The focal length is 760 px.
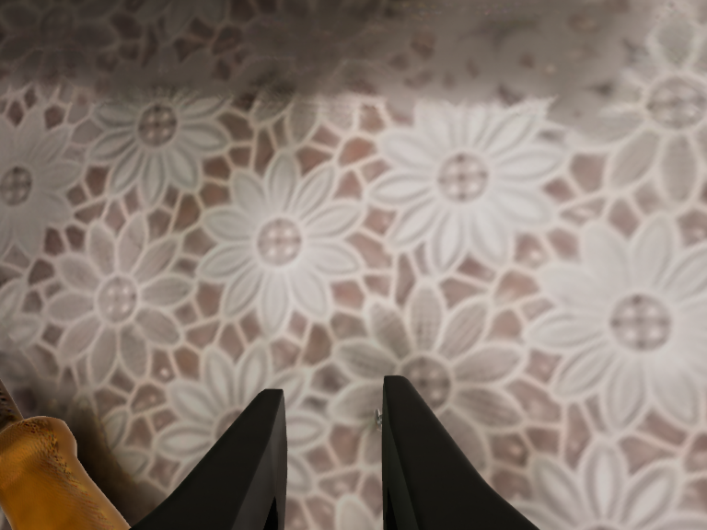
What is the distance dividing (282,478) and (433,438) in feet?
0.102

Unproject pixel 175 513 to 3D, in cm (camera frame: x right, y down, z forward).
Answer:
(-1.6, 2.3, 6.9)

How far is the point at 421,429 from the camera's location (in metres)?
0.082

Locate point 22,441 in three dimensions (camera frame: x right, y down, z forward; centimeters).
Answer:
(-6.2, 3.3, 14.2)

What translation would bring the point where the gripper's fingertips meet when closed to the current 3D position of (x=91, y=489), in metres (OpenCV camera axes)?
(-0.047, 0.021, 0.035)

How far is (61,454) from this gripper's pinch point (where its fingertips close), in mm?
67

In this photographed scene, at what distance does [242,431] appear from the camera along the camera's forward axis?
8.8 cm

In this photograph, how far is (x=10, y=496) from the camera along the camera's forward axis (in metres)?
0.139

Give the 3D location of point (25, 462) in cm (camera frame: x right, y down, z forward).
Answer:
(-6.1, 3.7, 14.1)

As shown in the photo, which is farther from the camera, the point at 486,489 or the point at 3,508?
the point at 3,508

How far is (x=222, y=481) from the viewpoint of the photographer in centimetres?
7.5

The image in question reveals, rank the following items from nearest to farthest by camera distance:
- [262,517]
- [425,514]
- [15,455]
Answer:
[425,514] < [262,517] < [15,455]

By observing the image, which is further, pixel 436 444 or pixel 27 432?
pixel 27 432

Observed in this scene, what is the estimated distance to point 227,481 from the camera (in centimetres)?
7.5

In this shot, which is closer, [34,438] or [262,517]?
[262,517]

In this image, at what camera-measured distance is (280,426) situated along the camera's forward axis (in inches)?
3.92

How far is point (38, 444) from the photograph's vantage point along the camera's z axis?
143mm

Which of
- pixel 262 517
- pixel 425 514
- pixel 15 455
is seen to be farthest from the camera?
pixel 15 455

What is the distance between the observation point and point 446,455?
7.5 cm

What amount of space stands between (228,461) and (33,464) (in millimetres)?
78

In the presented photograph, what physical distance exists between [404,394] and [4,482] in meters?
0.088

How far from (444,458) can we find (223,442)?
26 mm

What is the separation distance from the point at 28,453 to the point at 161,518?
3.38 inches

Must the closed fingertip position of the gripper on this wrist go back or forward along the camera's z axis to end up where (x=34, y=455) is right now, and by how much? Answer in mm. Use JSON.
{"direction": "forward", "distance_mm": 34}

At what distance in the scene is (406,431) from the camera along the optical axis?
8.2cm
